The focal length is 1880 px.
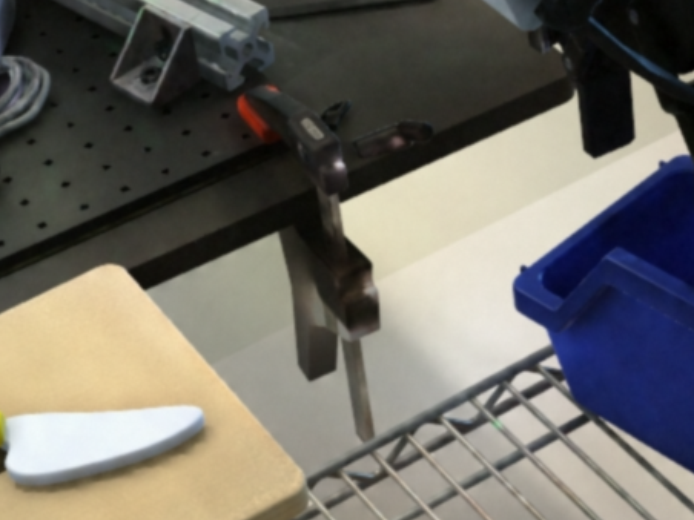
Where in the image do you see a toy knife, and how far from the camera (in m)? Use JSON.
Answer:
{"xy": [94, 445], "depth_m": 0.636}

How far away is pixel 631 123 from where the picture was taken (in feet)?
2.530

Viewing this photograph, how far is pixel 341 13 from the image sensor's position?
117.1 centimetres

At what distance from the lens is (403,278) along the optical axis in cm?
212.3

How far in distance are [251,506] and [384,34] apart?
57.8cm

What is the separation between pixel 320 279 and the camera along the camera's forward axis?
42.27 inches

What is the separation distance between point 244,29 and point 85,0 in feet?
0.424

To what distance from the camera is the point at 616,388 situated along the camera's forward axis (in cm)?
89.6

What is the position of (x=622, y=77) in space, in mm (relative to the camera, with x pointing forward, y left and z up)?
(756, -110, 73)

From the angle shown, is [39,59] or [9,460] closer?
[9,460]

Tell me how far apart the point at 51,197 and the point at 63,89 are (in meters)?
0.104

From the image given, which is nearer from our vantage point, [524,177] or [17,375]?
[17,375]

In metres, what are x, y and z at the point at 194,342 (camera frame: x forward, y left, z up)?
(2.082, 0.169, -0.092)

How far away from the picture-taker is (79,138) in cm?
108.4

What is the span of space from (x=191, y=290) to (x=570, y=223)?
1.447 feet

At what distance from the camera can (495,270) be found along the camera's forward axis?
2.115 meters

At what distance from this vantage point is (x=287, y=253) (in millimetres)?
1110

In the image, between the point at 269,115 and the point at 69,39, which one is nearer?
the point at 269,115
